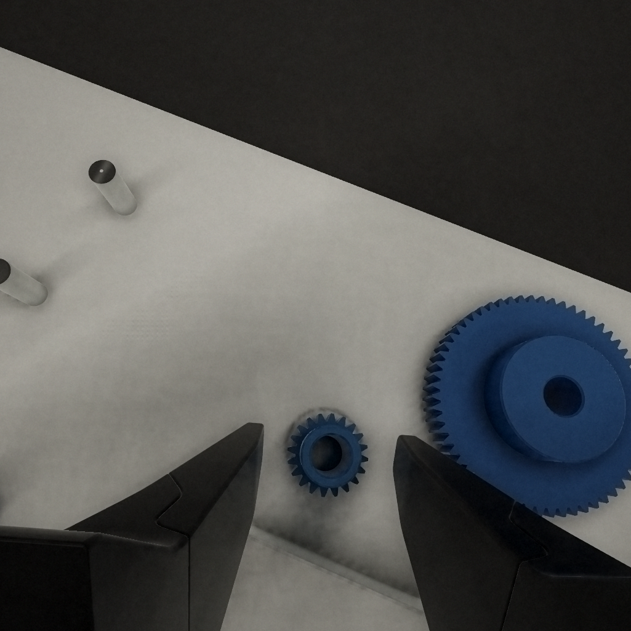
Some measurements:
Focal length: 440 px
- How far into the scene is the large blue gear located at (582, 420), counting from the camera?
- 113 mm.
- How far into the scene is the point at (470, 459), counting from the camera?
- 119 mm.
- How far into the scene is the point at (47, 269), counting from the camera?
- 138 mm.
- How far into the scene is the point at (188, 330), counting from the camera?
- 135 mm.
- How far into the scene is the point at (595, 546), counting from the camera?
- 123 mm.
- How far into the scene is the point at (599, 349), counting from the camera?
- 130 mm.
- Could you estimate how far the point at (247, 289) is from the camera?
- 140 mm.
